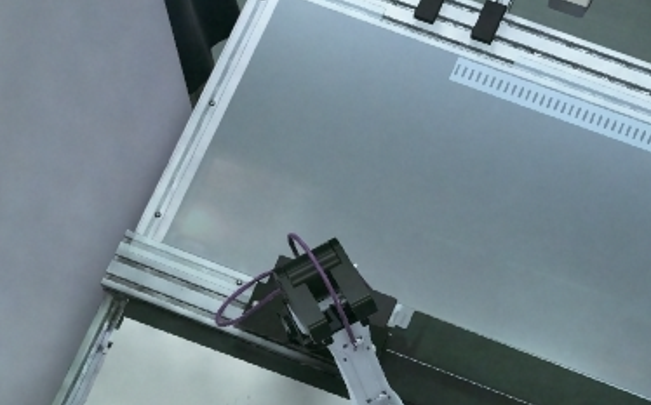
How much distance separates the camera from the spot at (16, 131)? 11.7ft.
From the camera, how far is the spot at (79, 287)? 13.3ft.
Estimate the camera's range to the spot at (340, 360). 12.1ft.
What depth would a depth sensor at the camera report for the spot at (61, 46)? 11.8ft.
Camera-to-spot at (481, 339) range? 13.3ft.
